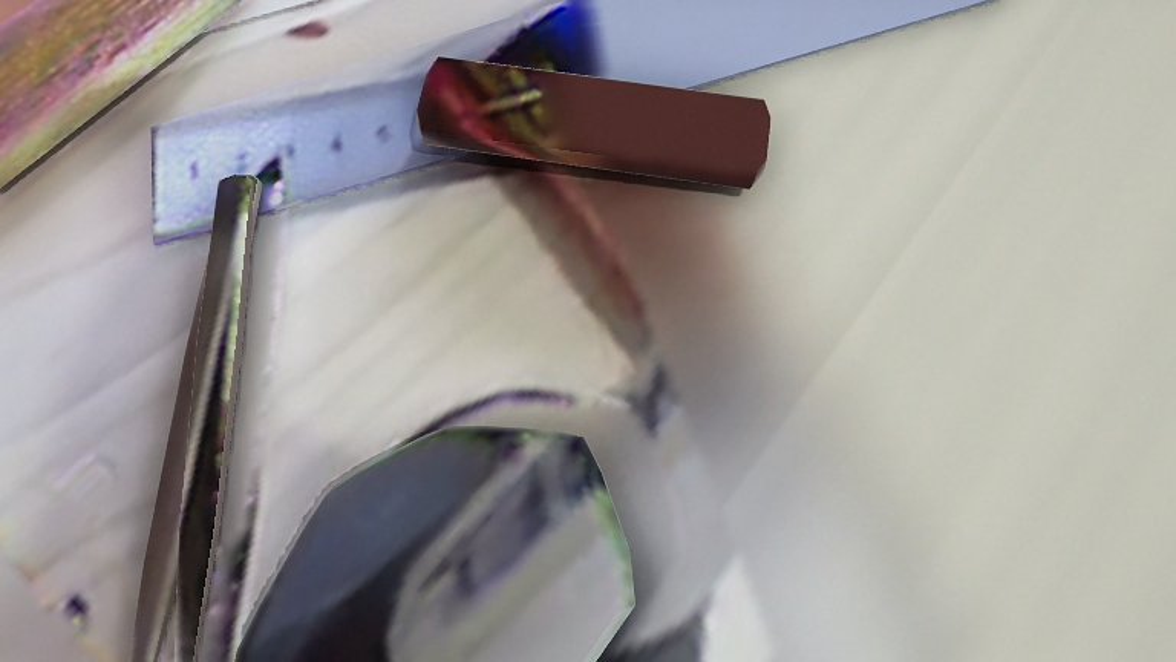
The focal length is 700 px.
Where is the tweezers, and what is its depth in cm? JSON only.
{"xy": [202, 434], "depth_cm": 12.5}
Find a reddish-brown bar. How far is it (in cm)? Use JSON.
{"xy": [565, 134], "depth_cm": 13.8}
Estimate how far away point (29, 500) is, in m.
0.13
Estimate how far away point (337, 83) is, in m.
0.16
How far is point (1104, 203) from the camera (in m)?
0.14
